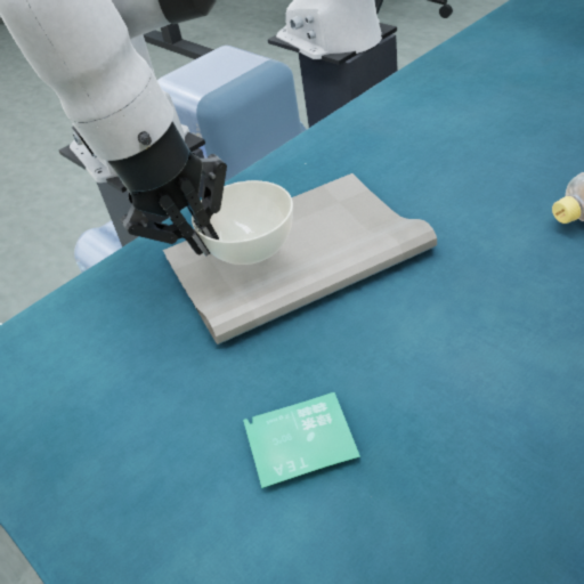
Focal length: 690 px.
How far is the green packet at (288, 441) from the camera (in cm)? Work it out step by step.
Physical size ≈ 9.9 cm
Edges: (252, 453), (346, 424)
Apparent size = sqrt((346 - 252)^2 + (453 - 424)^2) = 98 px
Depth = focal length * physical size / apparent size = 690 * 9.9 / 98 = 69.7 cm
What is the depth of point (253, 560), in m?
0.612
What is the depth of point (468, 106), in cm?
112.7
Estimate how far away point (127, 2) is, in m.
0.616
